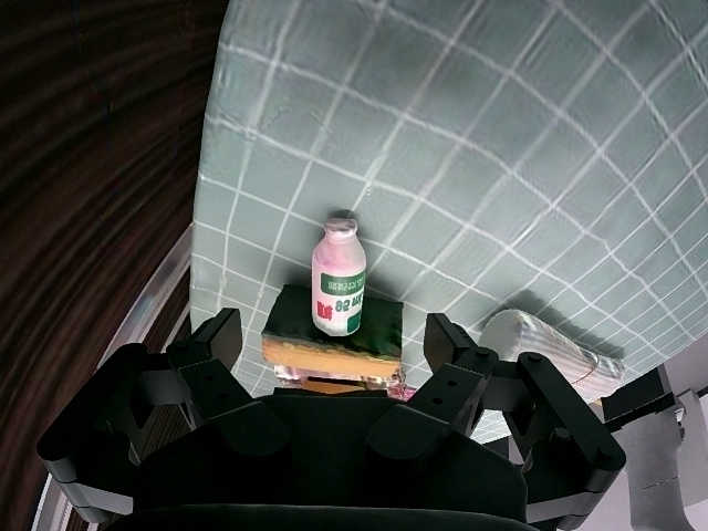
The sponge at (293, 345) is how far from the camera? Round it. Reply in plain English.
The depth is 0.23 m.
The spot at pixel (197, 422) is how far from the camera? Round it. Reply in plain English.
The depth is 0.08 m.
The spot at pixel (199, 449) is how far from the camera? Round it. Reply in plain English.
The depth is 0.06 m.
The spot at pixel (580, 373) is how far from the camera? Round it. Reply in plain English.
The depth is 0.25 m.
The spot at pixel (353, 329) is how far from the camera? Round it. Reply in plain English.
The depth is 0.24 m.
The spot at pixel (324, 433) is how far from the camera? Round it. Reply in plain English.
The depth is 0.07 m.
